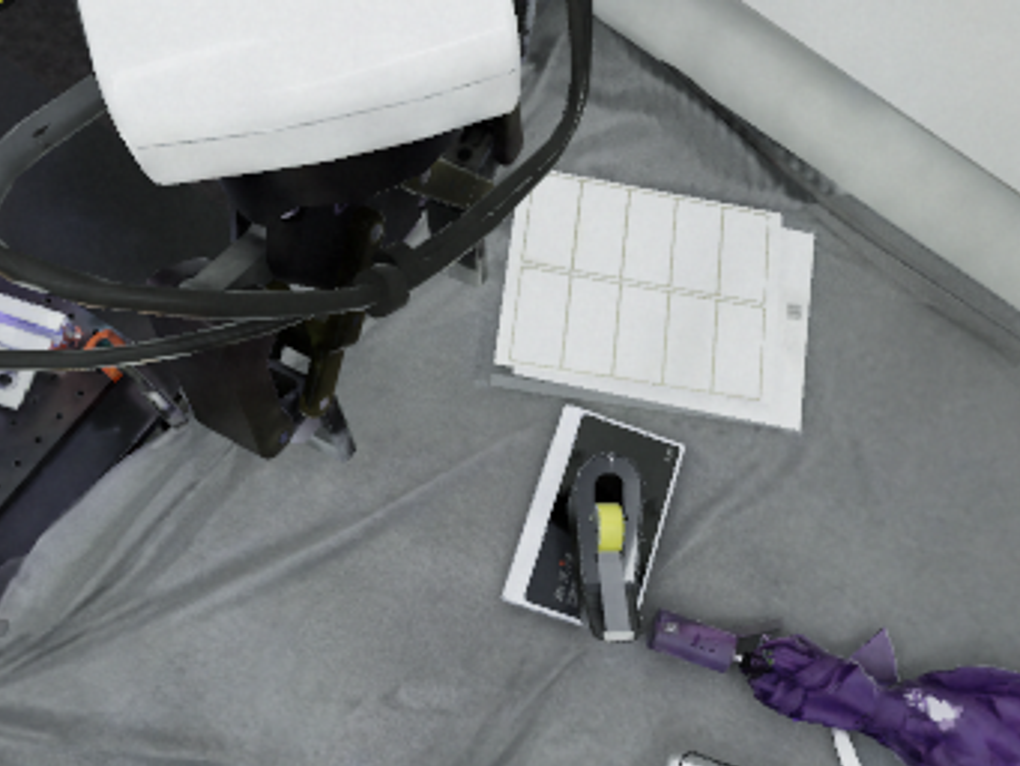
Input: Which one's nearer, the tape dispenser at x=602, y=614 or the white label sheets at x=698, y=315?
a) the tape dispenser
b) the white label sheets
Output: a
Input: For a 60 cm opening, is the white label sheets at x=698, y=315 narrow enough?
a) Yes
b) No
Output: a
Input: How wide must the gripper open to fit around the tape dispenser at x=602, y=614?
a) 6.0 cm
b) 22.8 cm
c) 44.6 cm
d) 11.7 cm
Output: a
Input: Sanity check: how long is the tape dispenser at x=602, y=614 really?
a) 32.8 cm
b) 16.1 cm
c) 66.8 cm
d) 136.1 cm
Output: b
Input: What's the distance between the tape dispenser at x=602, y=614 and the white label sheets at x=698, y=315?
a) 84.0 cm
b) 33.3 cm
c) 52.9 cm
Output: b
